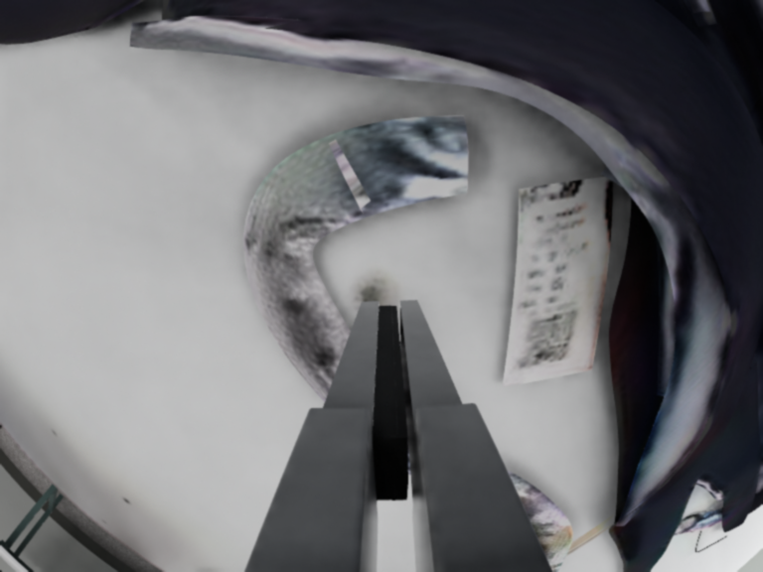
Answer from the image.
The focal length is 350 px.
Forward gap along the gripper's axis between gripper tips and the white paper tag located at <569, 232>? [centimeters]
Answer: 2.4 cm forward.
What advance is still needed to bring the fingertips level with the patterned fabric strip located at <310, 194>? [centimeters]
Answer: 2.0 cm forward.
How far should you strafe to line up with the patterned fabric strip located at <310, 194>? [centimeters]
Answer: Around 2.2 cm to the left.
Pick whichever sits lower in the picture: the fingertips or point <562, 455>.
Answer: In the picture, point <562, 455> appears lower than the fingertips.
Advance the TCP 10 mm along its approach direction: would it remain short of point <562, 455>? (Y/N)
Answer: Y
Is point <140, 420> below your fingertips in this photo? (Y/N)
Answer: Y.
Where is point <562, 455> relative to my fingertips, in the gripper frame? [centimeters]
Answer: You'd move 8.0 cm to the right, 7.8 cm down and 2.8 cm forward.
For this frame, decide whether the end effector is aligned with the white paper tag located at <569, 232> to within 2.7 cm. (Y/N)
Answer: N
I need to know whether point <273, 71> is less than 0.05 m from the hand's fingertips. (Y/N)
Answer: N
